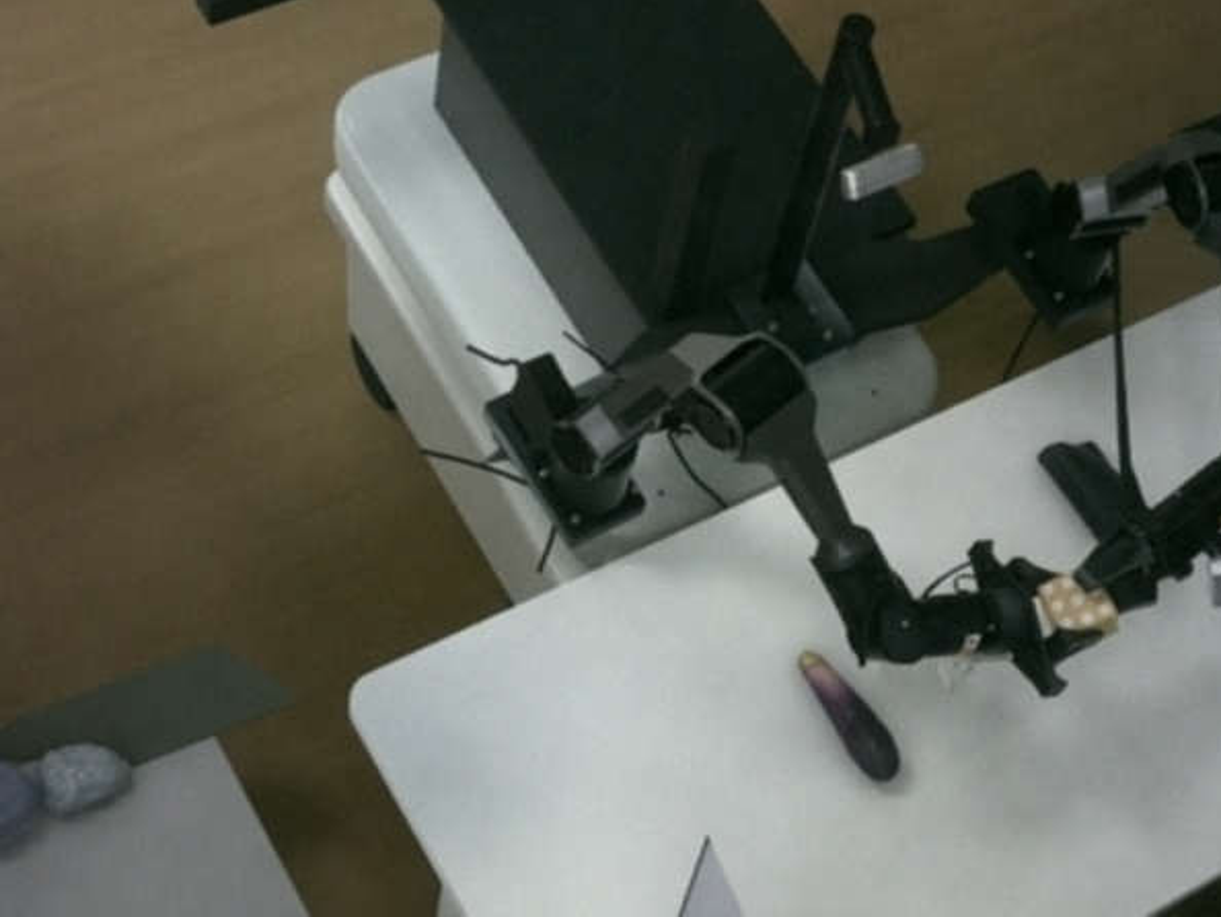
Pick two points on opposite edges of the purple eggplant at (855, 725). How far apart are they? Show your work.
Actual size ~ 16.0 cm
Endpoints: (800, 652), (894, 777)
Size in pixels = sqrt((894 - 800)**2 + (777 - 652)**2) = 156 px
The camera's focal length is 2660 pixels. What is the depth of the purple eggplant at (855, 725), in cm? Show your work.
Depth = focal length * actual size / size in pixels = 2660 * 16.0 / 156 = 272.8 cm
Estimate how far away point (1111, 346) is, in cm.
297.3
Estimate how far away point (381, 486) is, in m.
3.569
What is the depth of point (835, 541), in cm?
233.3
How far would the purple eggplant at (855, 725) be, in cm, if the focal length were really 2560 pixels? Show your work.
Depth = focal length * actual size / size in pixels = 2560 * 16.0 / 156 = 262.6 cm
